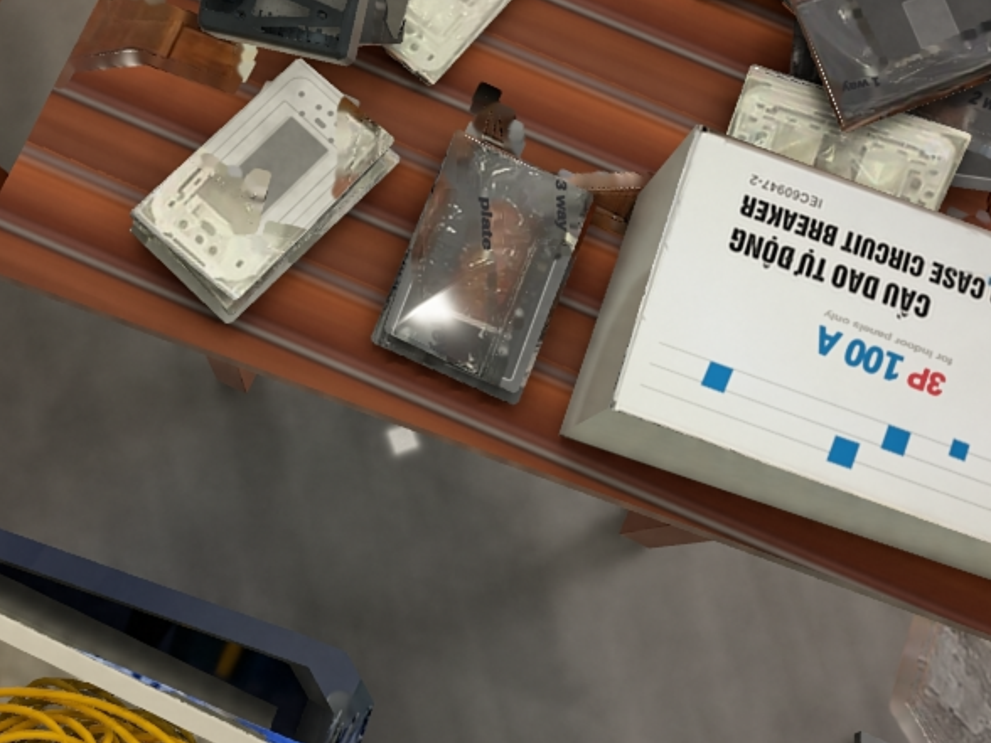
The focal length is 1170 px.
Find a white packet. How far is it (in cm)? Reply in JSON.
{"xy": [253, 224], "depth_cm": 62.0}
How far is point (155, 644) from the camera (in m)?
1.13
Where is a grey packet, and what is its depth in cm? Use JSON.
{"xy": [910, 58], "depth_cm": 65.5}
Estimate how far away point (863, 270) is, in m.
0.59
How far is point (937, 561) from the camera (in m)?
0.65
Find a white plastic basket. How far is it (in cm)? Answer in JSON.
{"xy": [51, 657], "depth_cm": 71.7}
